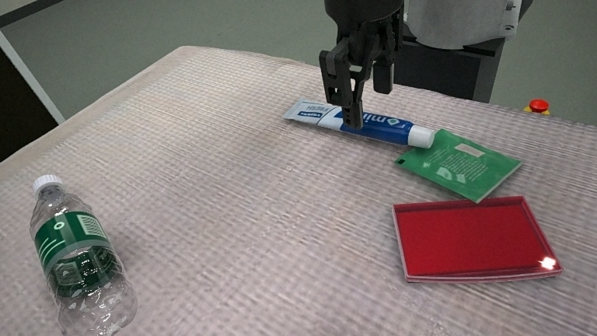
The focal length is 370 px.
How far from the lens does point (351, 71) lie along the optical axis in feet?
1.24

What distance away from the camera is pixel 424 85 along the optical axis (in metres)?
0.65

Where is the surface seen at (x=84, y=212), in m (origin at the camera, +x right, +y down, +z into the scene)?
(-0.216, 0.045, 0.377)

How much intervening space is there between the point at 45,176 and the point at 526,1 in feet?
2.54

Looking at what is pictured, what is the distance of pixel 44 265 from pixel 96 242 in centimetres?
4.5

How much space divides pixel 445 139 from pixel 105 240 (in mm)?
379

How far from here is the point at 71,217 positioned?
0.36m

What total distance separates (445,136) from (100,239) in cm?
38.6

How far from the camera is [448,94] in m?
0.63

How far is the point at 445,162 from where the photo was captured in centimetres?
40.4

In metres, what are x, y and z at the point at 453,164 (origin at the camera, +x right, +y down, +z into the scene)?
(0.165, -0.004, 0.399)

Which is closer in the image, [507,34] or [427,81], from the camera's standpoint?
[507,34]

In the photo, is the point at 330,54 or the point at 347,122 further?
the point at 347,122

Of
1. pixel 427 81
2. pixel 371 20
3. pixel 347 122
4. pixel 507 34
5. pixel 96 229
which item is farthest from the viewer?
pixel 427 81

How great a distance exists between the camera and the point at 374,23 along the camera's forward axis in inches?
14.45

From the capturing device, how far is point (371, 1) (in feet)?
1.06

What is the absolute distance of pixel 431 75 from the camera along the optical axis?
24.67 inches
